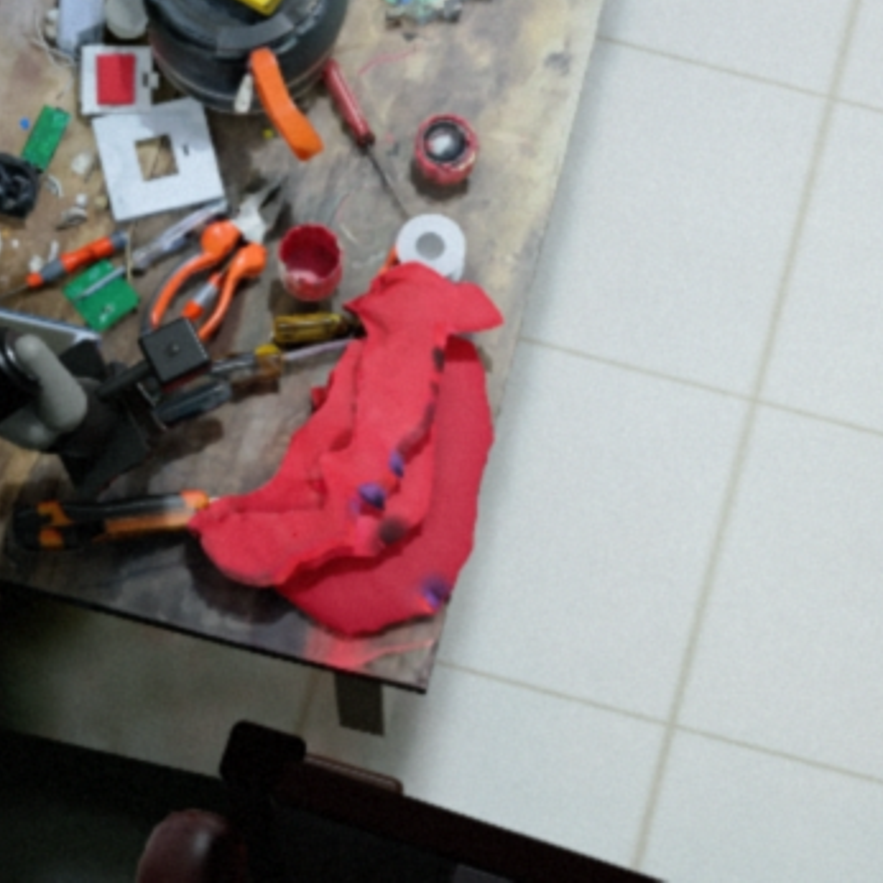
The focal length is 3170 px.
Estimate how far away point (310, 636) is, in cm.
239.0
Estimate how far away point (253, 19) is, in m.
2.434
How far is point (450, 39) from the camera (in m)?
2.560
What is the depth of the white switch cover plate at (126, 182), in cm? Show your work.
Actual span ≈ 8.8 cm
Opposite edges: (102, 172), (211, 147)
Span in pixels = sqrt((211 - 102)^2 + (172 - 147)^2) = 112 px
Distance from the camera = focal length * actual span / span in pixels = 3170 * 8.8 / 112 = 249.1 cm
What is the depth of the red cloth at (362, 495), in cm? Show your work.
Actual span ≈ 27.2 cm
Opposite edges: (288, 599), (497, 308)
Span in pixels = sqrt((497 - 288)^2 + (599 - 308)^2) = 358 px
Distance from the camera = focal length * actual span / span in pixels = 3170 * 27.2 / 358 = 240.8 cm
